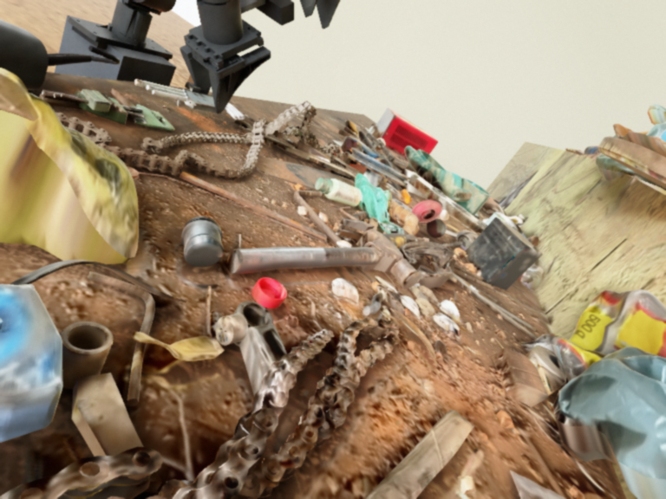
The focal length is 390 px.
Operator: depth from camera for the blue faceted box @ (24,363)
Robot: About 0.163 meters
Operator: I'm wondering how far the blue faceted box @ (24,363) is from the flat beige-grey strip @ (442,435).
Robot: About 0.279 meters
Operator: The flat beige-grey strip @ (442,435) — depth?
Robot: About 0.311 meters
